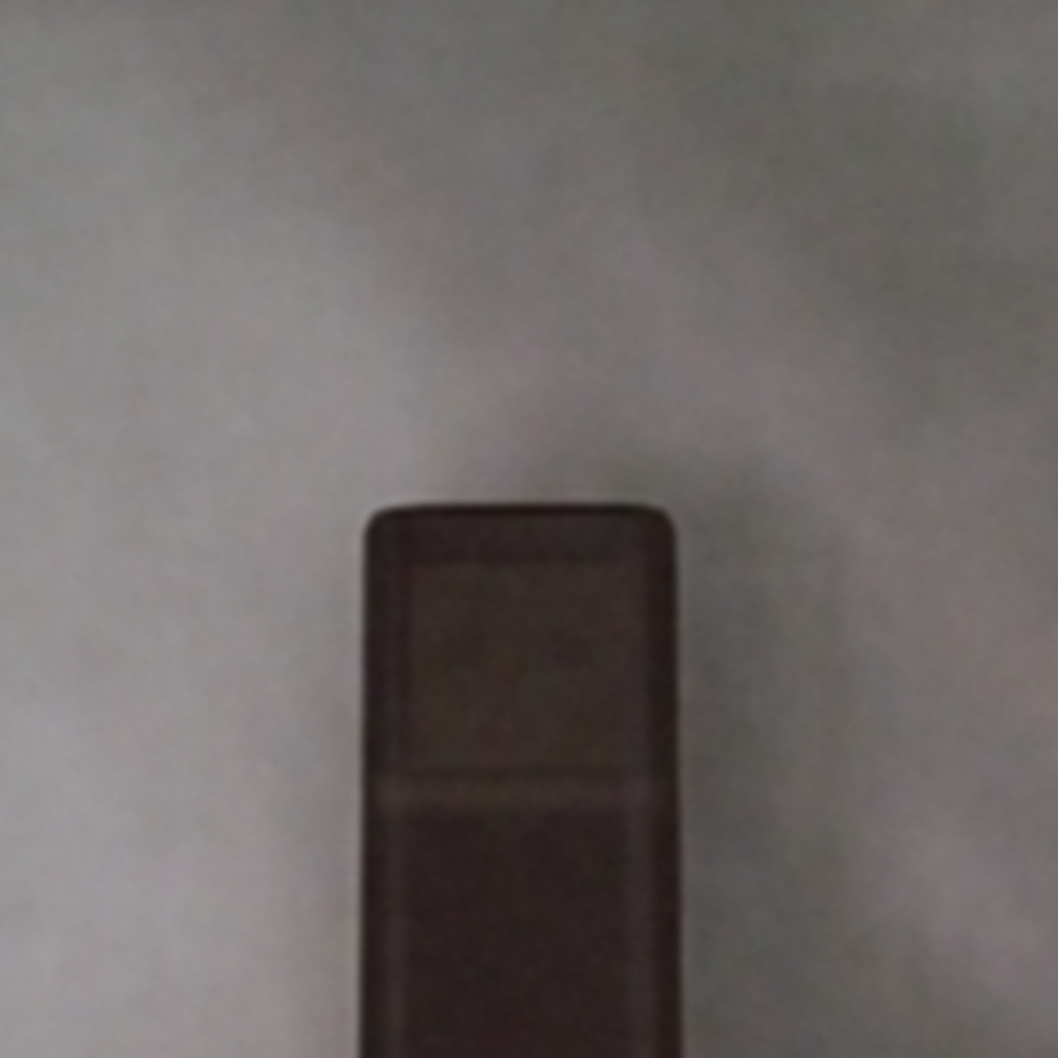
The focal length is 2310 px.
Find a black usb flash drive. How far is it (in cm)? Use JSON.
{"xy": [456, 1011], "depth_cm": 12.5}
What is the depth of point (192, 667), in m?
0.171
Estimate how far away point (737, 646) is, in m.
0.170
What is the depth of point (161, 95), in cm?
17.5
